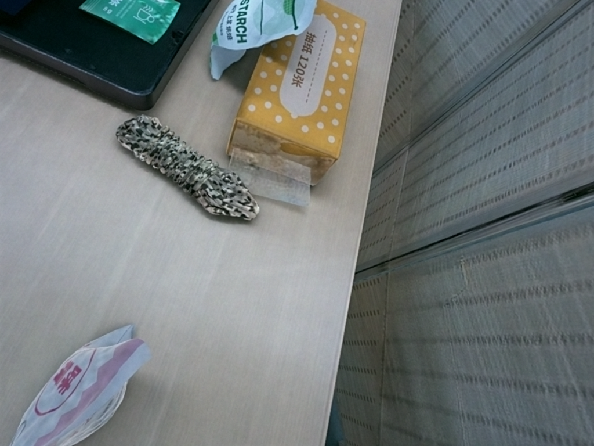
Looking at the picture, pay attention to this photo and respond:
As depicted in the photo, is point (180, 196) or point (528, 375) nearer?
point (180, 196)

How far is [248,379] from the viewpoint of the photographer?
1.170 feet

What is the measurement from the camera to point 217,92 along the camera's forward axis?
46.5cm

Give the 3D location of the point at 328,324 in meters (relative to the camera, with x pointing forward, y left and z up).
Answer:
(0.405, -0.039, -0.124)

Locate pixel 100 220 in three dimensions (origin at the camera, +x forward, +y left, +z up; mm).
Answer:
(362, 216, 2)

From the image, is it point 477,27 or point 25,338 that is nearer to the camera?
point 25,338

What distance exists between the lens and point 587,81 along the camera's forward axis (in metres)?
0.50

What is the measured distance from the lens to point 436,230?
64.2 cm

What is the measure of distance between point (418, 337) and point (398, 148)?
0.66 metres

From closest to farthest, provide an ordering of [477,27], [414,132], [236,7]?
[236,7]
[477,27]
[414,132]

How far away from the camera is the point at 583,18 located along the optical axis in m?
0.60

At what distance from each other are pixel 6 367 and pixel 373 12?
75.6cm

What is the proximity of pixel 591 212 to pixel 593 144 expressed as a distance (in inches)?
3.83

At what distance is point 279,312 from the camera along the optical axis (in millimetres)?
391

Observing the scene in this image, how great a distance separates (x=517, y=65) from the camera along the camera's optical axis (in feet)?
2.35

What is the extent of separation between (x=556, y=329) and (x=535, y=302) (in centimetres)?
4.0

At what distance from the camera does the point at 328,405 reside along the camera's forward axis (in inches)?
14.72
